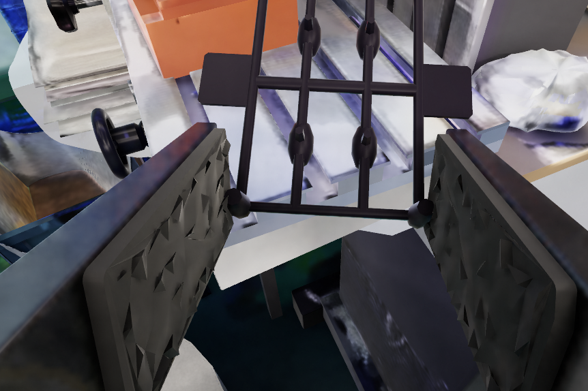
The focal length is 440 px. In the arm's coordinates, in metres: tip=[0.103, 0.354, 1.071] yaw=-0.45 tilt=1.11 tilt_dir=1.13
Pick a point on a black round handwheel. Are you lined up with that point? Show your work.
Black round handwheel: pixel (122, 136)
Going straight down, the gripper lands: below the picture
Gap right in the picture ≈ -0.130 m
Gap up in the picture ≈ 0.136 m
Picture right, in the arm's axes = (cos(yaw), sin(yaw)) = (cos(-0.45), sin(-0.45)) = (0.900, -0.435)
Picture up, in the arm's axes = (-sin(yaw), cos(yaw)) = (0.435, 0.900)
Move = gap right × picture right + gap up × picture up = -0.130 × (0.900, -0.435) + 0.136 × (0.435, 0.900) = (-0.058, 0.179) m
New position = tip + move = (0.103, 0.354) + (-0.058, 0.179) = (0.045, 0.533) m
Distance to move = √((-0.058)² + 0.179²) = 0.188 m
Lined up (within 0.02 m)? 0.188 ≥ 0.02, so no
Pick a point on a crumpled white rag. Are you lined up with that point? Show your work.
Crumpled white rag: pixel (539, 83)
Going straight down, the gripper lands: below the picture
Gap right in the picture ≈ 0.126 m
Gap up in the picture ≈ 0.166 m
Picture right, in the arm's axes = (cos(yaw), sin(yaw)) = (cos(-0.45), sin(-0.45)) = (0.900, -0.435)
Picture up, in the arm's axes = (-sin(yaw), cos(yaw)) = (0.435, 0.900)
Move = gap right × picture right + gap up × picture up = 0.126 × (0.900, -0.435) + 0.166 × (0.435, 0.900) = (0.186, 0.095) m
New position = tip + move = (0.103, 0.354) + (0.186, 0.095) = (0.289, 0.449) m
Distance to move = √(0.186² + 0.095²) = 0.209 m
Lined up (within 0.02 m)? 0.209 ≥ 0.02, so no
